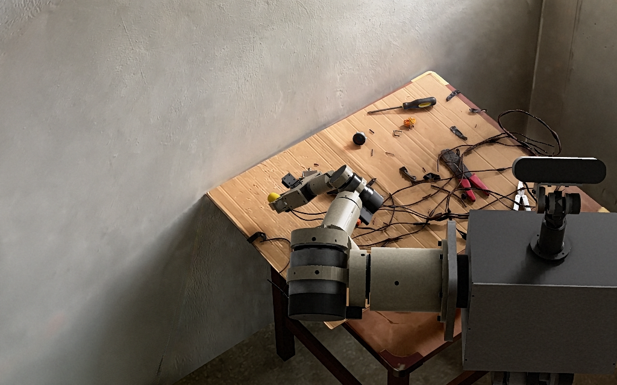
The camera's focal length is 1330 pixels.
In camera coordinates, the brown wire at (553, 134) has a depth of 3.41 metres.
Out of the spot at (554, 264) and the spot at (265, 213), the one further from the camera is the spot at (265, 213).
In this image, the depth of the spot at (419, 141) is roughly 3.45 metres.
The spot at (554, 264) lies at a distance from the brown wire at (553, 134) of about 1.11 metres.
